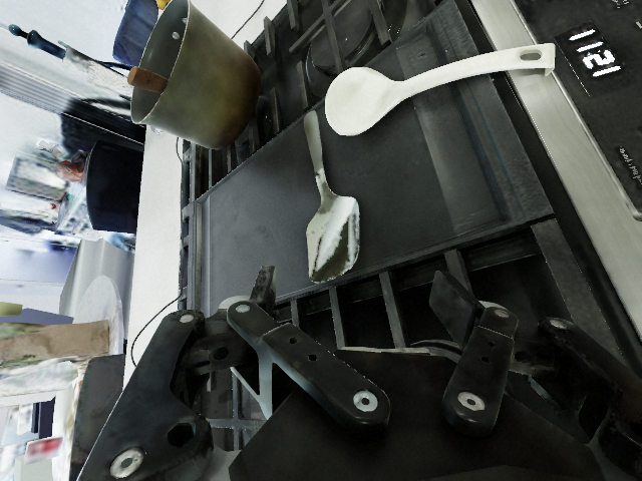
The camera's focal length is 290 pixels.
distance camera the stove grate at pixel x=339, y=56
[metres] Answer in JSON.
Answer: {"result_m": 0.36}
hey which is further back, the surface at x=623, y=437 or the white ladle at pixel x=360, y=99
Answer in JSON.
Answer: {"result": "white ladle at pixel x=360, y=99"}
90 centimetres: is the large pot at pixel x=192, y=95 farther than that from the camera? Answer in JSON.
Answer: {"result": false}
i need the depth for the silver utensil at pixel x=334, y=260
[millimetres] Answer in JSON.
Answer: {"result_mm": 289}
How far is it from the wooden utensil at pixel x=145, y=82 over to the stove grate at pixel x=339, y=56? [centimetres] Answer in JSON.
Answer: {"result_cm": 23}
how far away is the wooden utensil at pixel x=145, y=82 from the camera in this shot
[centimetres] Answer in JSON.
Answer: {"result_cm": 35}
